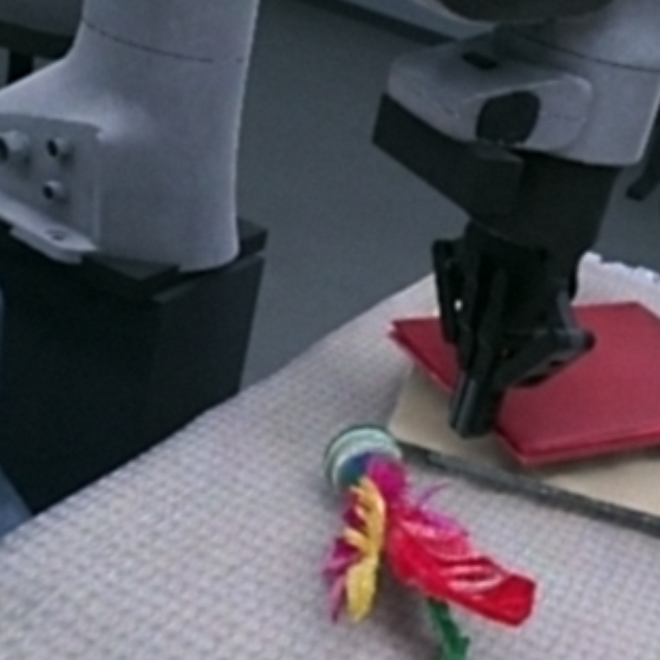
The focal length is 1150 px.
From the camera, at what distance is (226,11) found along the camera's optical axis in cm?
77.5

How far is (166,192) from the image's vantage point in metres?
0.81

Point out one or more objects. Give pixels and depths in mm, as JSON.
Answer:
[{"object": "feathered shuttlecock", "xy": [446, 554], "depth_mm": 503}]

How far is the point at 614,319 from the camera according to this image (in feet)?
2.66

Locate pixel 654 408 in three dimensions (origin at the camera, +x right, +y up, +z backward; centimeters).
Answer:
(20.2, -4.9, -70.2)

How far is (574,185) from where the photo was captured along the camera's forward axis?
561mm

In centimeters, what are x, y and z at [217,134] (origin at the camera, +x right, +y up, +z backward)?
(-7.4, 12.9, -81.3)

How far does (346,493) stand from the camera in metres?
0.59

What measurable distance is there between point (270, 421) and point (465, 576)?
22.3cm

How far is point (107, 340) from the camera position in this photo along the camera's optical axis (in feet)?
2.72

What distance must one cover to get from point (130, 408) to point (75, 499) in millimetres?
271

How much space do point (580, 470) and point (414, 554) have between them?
191 mm

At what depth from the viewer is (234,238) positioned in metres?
0.87

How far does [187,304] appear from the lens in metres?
0.83
